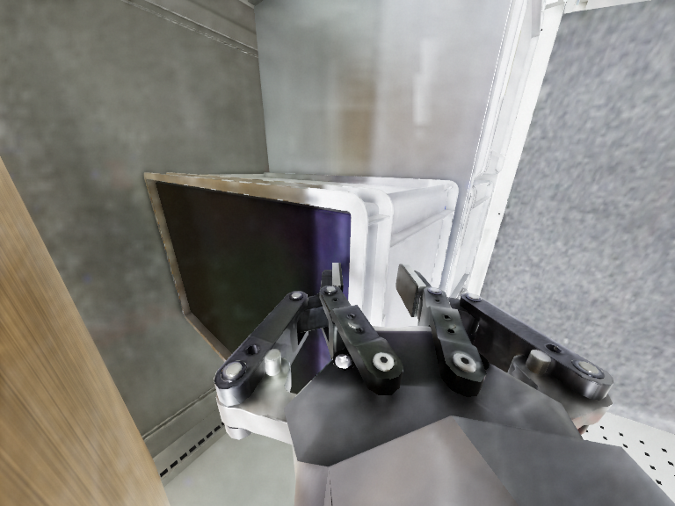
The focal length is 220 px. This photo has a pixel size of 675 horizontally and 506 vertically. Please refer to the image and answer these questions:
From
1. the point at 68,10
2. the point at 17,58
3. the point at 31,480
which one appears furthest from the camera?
the point at 68,10

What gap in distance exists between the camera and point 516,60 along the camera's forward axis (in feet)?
1.622

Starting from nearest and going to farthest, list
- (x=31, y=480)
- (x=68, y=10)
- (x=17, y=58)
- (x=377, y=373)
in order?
(x=377, y=373), (x=31, y=480), (x=17, y=58), (x=68, y=10)

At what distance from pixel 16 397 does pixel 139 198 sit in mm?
536

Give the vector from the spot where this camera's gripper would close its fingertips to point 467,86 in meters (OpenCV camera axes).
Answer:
(0.183, -0.281, 0.179)

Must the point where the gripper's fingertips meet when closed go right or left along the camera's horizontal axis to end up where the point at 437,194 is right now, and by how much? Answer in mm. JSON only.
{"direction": "right", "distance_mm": 134}

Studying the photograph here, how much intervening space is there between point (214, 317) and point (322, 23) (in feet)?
2.255

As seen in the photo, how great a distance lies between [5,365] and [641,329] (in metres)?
1.244

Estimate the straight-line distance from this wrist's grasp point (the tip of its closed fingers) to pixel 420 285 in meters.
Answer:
0.046

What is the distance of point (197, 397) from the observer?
73.9 cm

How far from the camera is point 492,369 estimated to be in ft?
0.257

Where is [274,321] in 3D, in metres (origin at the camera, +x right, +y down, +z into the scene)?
(-0.027, 0.030, 0.095)

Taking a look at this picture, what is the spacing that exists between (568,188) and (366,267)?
0.874 meters

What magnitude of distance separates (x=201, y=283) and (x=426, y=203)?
1.593 feet

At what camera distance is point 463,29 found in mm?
332

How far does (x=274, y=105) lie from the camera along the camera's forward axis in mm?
621

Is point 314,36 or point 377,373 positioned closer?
point 377,373

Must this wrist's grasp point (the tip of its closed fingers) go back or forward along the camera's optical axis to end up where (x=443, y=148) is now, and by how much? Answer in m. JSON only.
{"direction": "forward", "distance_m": 0.222}

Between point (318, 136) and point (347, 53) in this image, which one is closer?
point (347, 53)

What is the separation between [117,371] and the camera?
1.808 feet

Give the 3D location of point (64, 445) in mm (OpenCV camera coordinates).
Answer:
(-168, 119, 135)

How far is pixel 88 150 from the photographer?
0.430 meters

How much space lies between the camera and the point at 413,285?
0.443 feet

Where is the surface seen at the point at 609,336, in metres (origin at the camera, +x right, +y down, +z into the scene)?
(0.891, 0.272, 0.716)

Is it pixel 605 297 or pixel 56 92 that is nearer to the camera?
pixel 56 92

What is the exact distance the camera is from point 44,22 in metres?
0.362

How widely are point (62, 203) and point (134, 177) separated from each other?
126 mm
